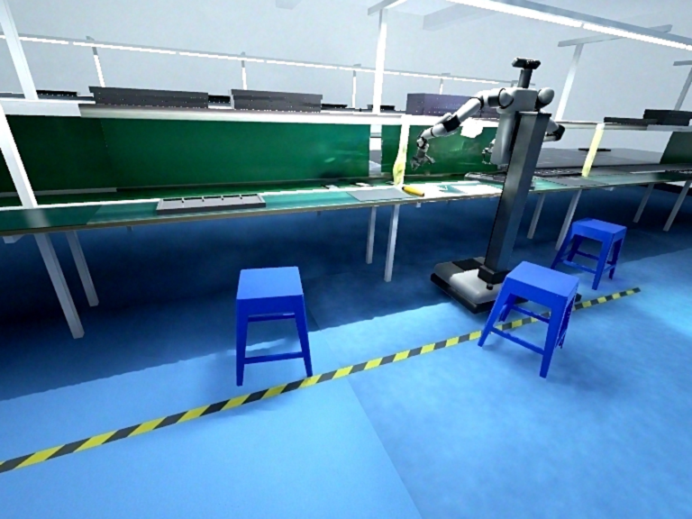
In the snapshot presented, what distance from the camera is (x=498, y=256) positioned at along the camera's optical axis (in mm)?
2080

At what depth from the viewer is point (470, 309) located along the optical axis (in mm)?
2097

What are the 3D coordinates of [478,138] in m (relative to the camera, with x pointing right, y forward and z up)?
(1.134, 2.821, 1.041)

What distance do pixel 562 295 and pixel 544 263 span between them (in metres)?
1.639

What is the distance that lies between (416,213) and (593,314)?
232.7 cm

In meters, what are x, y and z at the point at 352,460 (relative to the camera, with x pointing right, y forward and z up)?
(0.026, 1.252, -0.768)

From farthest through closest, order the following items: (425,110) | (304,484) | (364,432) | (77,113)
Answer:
(425,110)
(77,113)
(364,432)
(304,484)

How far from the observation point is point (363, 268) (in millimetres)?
2744

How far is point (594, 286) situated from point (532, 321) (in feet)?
2.824

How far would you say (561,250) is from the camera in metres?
2.716

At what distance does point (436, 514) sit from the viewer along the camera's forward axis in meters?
1.100

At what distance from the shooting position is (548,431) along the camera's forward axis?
1407 millimetres

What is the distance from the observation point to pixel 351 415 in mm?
1433

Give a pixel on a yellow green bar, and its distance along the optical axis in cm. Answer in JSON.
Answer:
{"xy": [402, 150], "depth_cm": 212.3}

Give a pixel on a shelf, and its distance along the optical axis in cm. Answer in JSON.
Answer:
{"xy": [227, 113], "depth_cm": 169.0}

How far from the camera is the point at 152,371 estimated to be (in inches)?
63.50

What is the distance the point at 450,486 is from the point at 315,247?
2.227 meters

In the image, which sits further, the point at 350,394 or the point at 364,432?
the point at 350,394

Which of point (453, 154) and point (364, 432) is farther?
point (453, 154)

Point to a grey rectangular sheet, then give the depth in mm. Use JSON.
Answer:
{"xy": [373, 195], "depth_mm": 1972}
